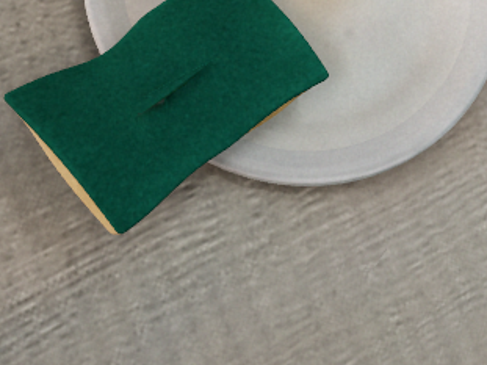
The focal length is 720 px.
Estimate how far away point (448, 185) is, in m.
0.31
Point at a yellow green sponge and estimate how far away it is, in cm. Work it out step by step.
Position in the image: (113, 108)
Endpoints: (57, 169), (275, 3)
Apparent size = √((275 − 57)² + (169 − 3)²) = 274 px
Physical size ≈ 9.8 cm
Depth = focal length × physical size ÷ apparent size = 720 × 9.8 ÷ 274 = 25.8 cm
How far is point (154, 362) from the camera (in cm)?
27.6
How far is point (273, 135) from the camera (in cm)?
29.6
